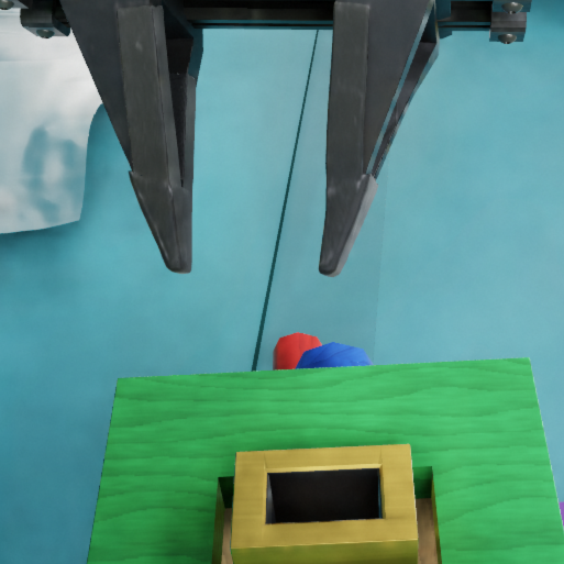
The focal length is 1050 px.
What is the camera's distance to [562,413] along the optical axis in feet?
1.12

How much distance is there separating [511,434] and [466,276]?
0.21 meters

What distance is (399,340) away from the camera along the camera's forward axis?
1.213 ft

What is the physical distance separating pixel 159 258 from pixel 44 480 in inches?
4.13

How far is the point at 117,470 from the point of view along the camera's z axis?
19.0 cm

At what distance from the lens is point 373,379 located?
0.654 ft

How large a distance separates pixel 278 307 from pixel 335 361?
0.395ft

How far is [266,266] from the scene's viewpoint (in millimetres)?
403

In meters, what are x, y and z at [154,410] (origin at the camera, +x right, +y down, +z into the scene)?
(-0.024, 0.024, 0.199)

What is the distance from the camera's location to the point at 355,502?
183 mm

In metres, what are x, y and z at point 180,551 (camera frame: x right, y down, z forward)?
(-0.017, 0.045, 0.177)

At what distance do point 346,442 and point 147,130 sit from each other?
13.1 cm

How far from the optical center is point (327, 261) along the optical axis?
0.955 ft

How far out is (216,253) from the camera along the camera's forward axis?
41.1 cm

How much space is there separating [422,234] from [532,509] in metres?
0.24

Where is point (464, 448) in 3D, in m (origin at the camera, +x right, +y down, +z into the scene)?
(0.033, 0.030, 0.186)

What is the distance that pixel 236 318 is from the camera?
385 millimetres

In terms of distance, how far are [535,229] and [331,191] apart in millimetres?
148
